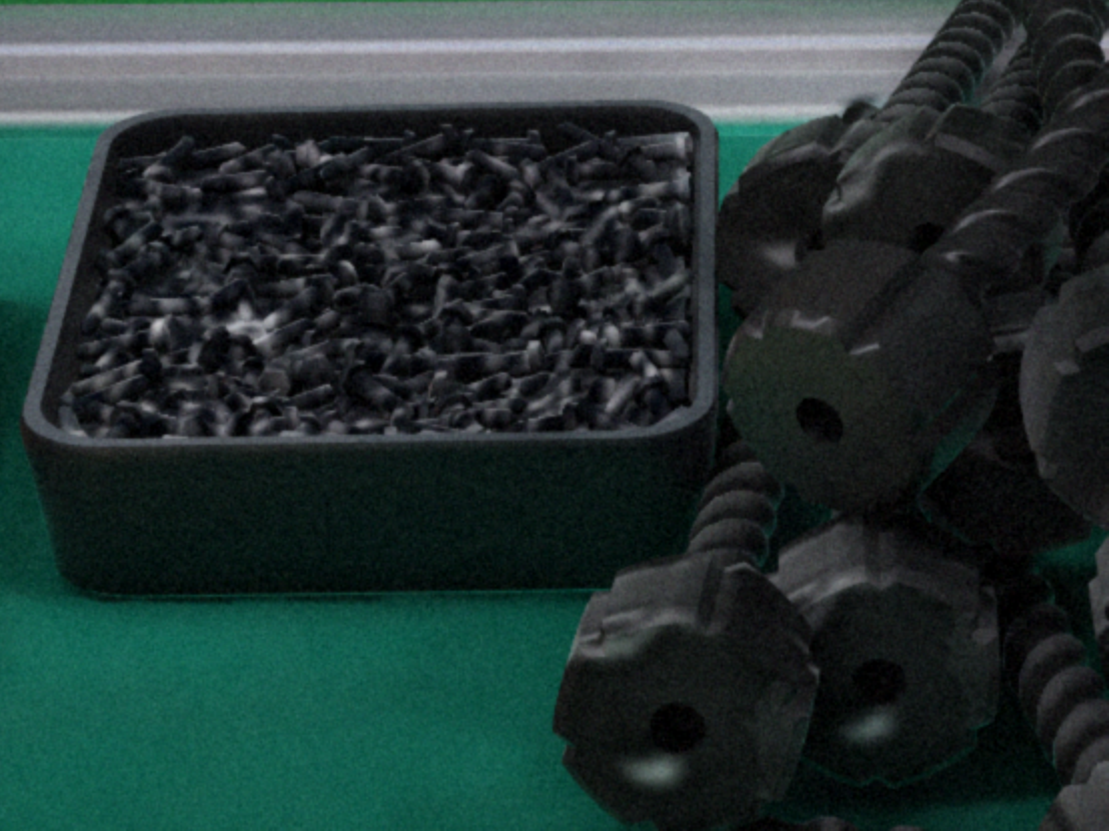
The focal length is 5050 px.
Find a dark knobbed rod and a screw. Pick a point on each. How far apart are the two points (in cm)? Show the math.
Dark knobbed rod: at (655, 677), depth ≈ 50.2 cm
Screw: at (381, 397), depth ≈ 57.5 cm
Offset in the image plane ≈ 3.9 cm
Depth offset = 57.5 − 50.2 = 7.3 cm
Total distance = √(offset in the image plane² + depth offset²) = √(3.9² + 7.3²) = 8.3 cm
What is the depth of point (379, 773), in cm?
53.6
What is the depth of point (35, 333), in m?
0.64
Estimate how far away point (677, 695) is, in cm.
50.2
